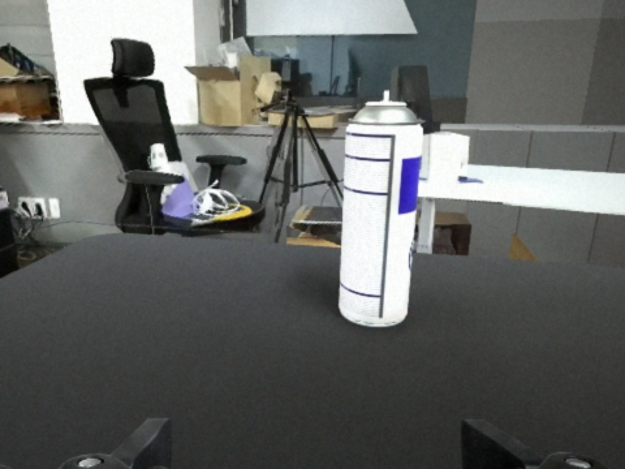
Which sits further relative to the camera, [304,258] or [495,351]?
[304,258]

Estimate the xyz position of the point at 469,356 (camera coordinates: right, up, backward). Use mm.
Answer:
(117, -92, -357)

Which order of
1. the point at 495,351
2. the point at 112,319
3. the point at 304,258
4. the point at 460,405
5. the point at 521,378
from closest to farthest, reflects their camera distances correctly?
1. the point at 460,405
2. the point at 521,378
3. the point at 495,351
4. the point at 112,319
5. the point at 304,258

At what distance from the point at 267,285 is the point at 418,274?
16.6 cm

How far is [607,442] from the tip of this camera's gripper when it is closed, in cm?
21.4

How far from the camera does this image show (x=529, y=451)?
0.11 m

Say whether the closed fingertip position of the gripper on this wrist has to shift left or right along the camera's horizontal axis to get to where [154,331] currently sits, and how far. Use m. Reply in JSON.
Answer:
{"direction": "left", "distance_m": 0.130}

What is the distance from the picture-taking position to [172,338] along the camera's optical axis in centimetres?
36.6

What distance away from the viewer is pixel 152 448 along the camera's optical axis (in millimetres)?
114

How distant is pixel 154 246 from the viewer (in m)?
0.58

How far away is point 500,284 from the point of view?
49.1 centimetres

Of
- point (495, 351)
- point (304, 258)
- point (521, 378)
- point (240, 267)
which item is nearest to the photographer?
point (521, 378)

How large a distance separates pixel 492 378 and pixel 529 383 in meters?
0.02

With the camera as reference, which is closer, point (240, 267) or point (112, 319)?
point (112, 319)

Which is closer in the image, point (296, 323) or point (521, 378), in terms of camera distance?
point (521, 378)

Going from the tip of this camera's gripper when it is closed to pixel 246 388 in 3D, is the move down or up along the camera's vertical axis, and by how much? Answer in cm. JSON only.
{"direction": "down", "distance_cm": 3.7}

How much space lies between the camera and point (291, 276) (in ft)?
1.63

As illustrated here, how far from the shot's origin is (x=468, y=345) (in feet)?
1.22

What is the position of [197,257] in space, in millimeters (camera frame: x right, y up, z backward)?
(-139, -28, -546)

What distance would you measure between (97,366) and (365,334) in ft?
0.68

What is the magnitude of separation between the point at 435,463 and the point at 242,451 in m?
0.10

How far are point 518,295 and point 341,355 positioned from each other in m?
0.21

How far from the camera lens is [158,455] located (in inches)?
4.69

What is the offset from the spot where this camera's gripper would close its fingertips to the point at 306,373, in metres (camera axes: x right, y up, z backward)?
(-0.004, -0.032, -0.176)

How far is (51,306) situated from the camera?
1.350 ft

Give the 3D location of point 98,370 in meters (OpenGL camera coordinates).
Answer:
(-0.153, -0.097, -0.320)

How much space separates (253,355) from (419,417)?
12.6 centimetres
